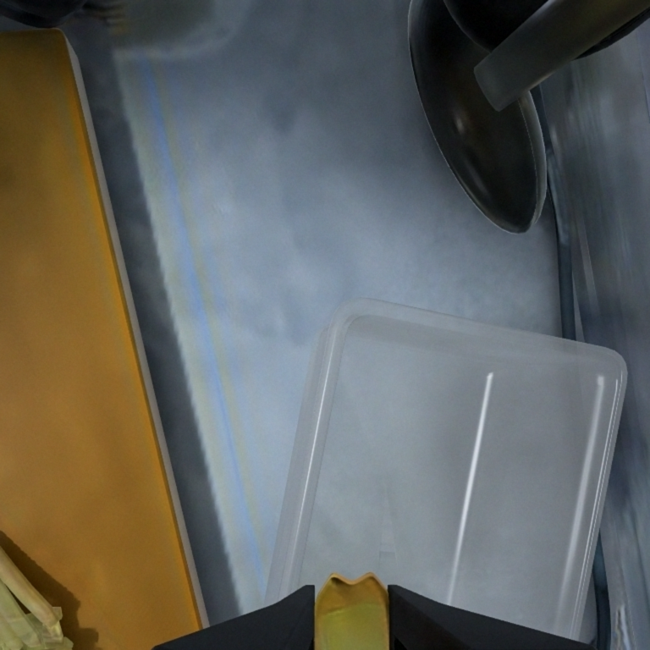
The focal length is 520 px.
Question: For pixel <52, 477> and pixel <224, 634>, whose distance to the camera is larger?
Answer: pixel <52, 477>

Question: For the dark ladle at <493, 164> and pixel <579, 22>, whose distance to the camera is larger?
Answer: the dark ladle at <493, 164>

Question: Where along the depth axis is pixel <438, 24>, counting from the camera? Measure in metres.
Answer: 0.191 metres

Question: What's the distance from my viewpoint to pixel <158, 481>? Measure in metres.
Answer: 0.215 metres

Question: How much distance separates the camera from pixel <30, 165>? Measure in metres.
Answer: 0.200 metres

Question: the depth at pixel <184, 558>? Measure in metres.
Answer: 0.219 metres

Question: What's the length of the vector from pixel <52, 477> to the dark ladle at <493, 164>? Measure in metres.
Answer: 0.214 metres

